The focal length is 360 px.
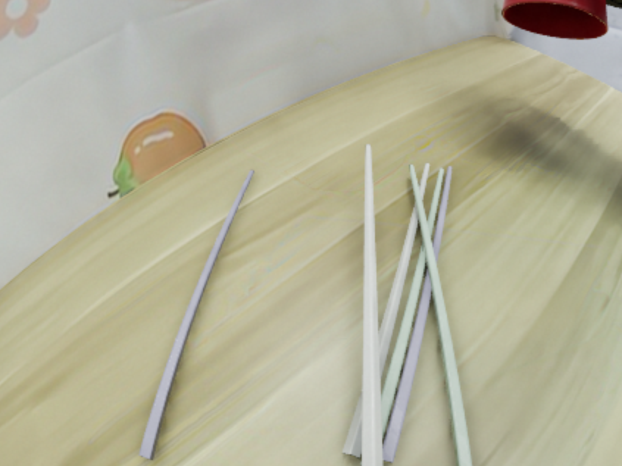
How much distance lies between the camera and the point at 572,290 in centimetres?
20.7

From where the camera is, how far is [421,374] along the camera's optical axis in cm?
19.0

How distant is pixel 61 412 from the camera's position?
0.191m

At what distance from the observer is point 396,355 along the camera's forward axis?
19.3 centimetres

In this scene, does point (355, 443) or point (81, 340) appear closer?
point (355, 443)

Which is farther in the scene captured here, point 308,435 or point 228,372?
point 228,372

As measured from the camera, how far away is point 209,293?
0.244 metres

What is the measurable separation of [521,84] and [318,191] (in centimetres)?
34.6

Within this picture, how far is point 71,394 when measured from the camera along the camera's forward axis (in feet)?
0.657

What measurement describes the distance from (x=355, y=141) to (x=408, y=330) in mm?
200

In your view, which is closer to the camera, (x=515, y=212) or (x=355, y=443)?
(x=355, y=443)

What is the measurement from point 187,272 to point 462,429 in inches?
8.24

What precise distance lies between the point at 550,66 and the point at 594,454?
1.862 ft

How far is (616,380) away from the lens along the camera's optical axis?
0.159 meters

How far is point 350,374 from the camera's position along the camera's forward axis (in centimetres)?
19.6

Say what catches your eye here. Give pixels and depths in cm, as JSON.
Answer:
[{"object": "lavender chopstick", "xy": [183, 334], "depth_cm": 21.7}, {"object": "green chopstick", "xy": [434, 278], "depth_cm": 21.7}]

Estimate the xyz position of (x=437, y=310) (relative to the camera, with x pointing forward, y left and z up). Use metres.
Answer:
(0.204, -0.075, -0.047)

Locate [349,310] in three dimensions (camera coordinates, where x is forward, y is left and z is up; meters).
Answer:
(0.223, -0.024, -0.049)
